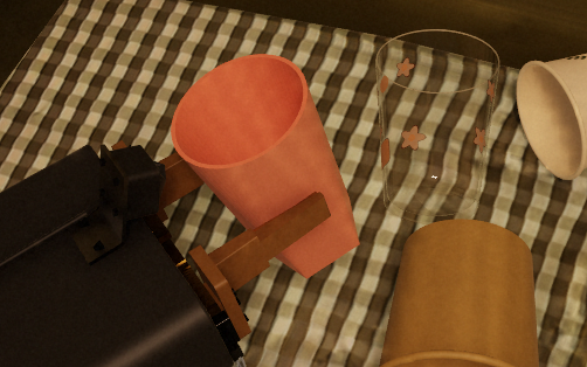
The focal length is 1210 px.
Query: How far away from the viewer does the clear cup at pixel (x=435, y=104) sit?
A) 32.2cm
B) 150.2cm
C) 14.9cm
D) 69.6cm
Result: D
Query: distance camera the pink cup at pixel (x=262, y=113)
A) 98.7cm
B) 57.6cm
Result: B
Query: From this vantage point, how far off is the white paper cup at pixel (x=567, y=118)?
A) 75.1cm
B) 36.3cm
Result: A
